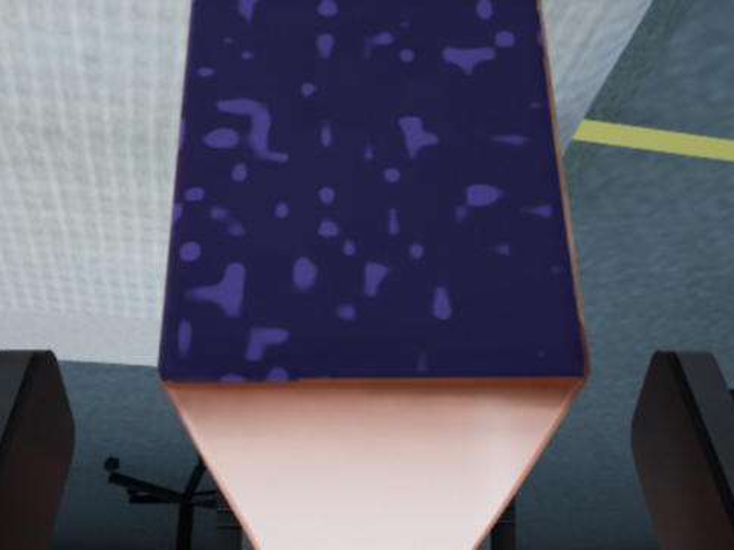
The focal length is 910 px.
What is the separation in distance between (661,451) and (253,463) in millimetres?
62

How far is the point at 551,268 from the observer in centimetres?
12.1

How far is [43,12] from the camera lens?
0.277 metres

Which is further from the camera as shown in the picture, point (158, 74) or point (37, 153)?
point (37, 153)

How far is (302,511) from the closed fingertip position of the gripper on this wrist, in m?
0.053

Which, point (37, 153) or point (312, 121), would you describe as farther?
point (37, 153)

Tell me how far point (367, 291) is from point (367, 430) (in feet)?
0.078

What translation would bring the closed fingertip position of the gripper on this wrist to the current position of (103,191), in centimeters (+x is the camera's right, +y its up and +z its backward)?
(-10.5, 4.7, -23.0)

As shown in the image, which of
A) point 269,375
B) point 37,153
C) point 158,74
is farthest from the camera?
point 37,153

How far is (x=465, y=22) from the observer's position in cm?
14.0

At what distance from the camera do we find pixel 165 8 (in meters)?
0.276

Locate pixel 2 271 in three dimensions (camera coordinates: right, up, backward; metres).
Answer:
(-0.174, 0.002, -0.432)

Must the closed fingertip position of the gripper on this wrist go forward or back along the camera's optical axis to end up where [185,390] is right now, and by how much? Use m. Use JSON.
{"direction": "back", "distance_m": 0.024}

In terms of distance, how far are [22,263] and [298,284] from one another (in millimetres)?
343

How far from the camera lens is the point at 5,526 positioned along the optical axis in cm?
11.0

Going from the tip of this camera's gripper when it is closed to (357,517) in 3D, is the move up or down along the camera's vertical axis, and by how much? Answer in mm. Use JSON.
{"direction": "down", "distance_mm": 36}

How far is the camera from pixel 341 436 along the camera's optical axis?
134mm

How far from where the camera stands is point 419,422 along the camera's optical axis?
128mm

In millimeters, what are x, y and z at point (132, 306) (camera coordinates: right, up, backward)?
(-121, -16, -468)

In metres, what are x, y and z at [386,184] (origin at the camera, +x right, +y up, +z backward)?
(0.003, 0.013, -0.126)

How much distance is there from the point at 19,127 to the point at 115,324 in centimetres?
17.9

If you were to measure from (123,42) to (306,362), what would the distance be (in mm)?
207

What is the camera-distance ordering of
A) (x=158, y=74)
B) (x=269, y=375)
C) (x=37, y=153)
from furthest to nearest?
(x=37, y=153)
(x=158, y=74)
(x=269, y=375)

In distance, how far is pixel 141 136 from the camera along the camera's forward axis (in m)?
0.335

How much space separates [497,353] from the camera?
0.115 meters

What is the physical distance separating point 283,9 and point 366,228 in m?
0.040
